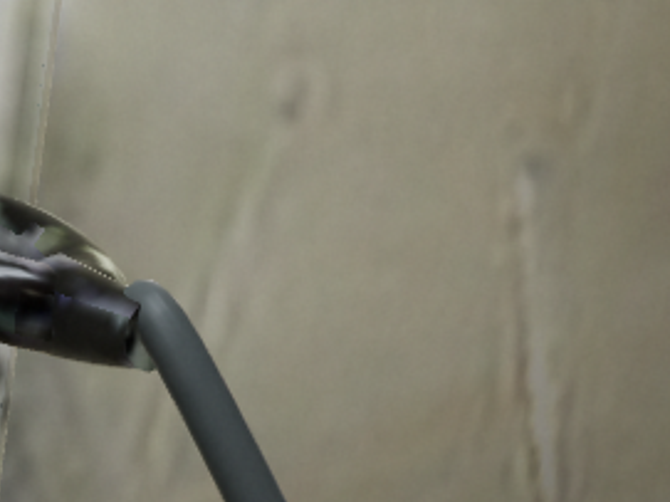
real distance the surface at [124, 201] to the surface at [485, 21]: 8.8cm
the surface at [537, 471] vs the surface at [199, 354] farther: the surface at [537, 471]
front-most of the surface at [542, 401], the surface at [258, 394]: the surface at [258, 394]
closest to lens, the surface at [124, 201] or the surface at [520, 53]: the surface at [124, 201]
lens-to-surface at [485, 21] distance: 40.9cm
